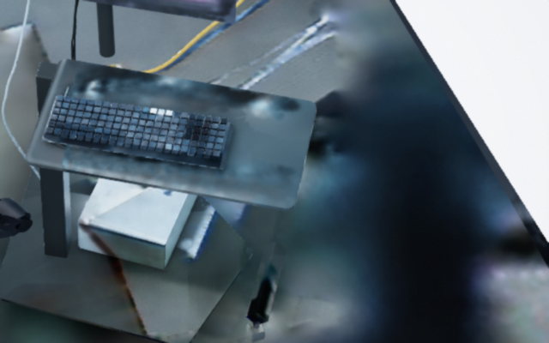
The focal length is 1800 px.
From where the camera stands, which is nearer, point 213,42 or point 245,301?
point 245,301

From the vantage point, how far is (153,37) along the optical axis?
5.79 m

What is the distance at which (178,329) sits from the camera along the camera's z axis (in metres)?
4.97

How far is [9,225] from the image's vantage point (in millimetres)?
4028

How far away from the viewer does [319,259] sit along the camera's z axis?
17.316 feet

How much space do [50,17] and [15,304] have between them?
1.13 metres

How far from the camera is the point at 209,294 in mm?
5047

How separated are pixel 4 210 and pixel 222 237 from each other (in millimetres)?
1211

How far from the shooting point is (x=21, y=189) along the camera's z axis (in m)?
5.38

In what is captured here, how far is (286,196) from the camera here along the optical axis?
14.066ft

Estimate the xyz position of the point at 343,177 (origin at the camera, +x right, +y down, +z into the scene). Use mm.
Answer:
(210, 17, 5477)

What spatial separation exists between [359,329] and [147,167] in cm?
108.3

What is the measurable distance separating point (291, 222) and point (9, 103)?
971mm

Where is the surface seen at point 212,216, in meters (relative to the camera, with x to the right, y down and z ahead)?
(-0.181, 0.131, 5.218)

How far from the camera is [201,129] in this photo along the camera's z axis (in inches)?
172.39

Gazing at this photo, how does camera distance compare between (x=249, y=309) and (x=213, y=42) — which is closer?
(x=249, y=309)

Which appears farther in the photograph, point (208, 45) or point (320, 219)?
point (208, 45)
